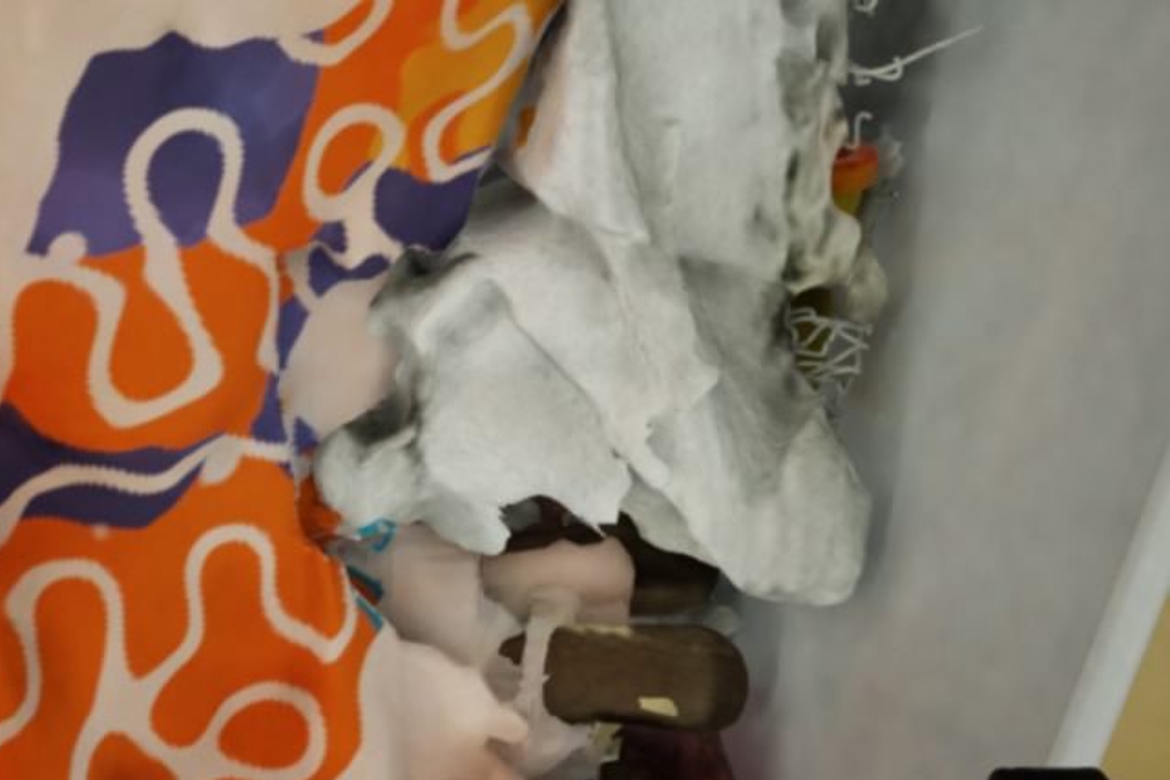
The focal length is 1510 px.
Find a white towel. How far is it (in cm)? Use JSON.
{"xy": [617, 150], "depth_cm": 25.0}
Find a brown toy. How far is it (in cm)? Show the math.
Pixel: (710, 682)
Endpoints: (542, 674), (748, 682)
Span in the image = √((748 − 542)² + (682 − 674)²) = 206 px
Physical span ≈ 4.5 cm
Distance = focal length × physical span ÷ span in the image = 1510 × 4.5 ÷ 206 = 33.0 cm
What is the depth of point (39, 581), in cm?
24.3
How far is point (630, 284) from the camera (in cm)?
26.0
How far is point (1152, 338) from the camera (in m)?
0.20
